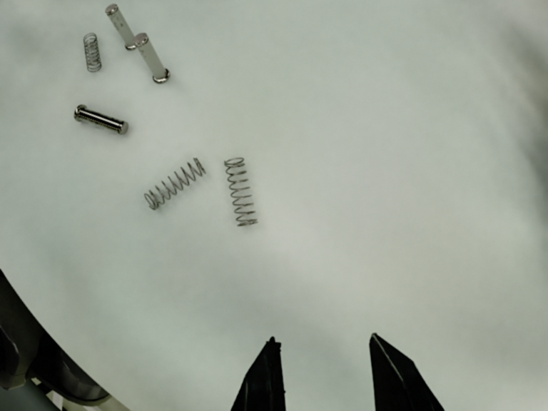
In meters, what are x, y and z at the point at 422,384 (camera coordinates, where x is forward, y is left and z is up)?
(0.060, -0.043, -0.052)

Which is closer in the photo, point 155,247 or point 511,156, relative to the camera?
point 155,247

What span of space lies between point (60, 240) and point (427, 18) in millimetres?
466

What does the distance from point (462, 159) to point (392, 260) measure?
127 mm

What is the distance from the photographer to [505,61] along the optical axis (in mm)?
250

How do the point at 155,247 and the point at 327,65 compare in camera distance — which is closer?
the point at 155,247

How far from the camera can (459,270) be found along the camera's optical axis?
212 millimetres

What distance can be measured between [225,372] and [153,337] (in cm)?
6.5

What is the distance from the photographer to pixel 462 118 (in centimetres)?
23.1

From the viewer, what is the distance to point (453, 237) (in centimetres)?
21.5

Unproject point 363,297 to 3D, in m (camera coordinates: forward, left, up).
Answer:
(0.206, -0.072, -0.074)

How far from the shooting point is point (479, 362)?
0.663 ft

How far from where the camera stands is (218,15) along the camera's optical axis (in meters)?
0.230

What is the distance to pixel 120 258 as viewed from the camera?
7.85 inches

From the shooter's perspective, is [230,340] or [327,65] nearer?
[230,340]

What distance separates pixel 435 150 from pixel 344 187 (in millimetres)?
103

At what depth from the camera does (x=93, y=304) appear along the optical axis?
19.3cm
